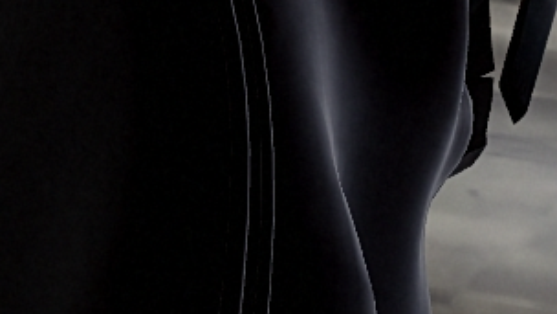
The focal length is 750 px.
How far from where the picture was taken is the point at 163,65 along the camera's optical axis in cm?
12.7

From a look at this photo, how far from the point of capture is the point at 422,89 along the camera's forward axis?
232 millimetres

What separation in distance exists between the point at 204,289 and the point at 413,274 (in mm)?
136

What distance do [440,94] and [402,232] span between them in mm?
47

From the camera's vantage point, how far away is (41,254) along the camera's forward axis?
0.426 feet

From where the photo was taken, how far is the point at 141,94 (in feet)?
0.413

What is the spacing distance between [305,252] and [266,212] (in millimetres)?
10

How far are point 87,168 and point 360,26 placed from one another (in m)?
0.110

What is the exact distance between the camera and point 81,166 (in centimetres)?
13.1

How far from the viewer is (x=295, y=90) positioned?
0.141 m

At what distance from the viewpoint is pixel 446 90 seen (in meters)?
0.242

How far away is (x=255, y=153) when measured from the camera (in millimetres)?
124

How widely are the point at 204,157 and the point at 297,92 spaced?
0.029m

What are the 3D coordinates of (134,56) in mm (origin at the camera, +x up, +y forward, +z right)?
(18, 132, -25)

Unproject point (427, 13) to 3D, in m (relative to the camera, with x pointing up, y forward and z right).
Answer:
(0.043, 0.234, 0.045)

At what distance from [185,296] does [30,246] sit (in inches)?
1.66

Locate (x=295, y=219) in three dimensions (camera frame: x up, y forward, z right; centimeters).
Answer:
(-1.0, 12.3, 0.3)

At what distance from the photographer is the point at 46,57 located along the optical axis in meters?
0.152
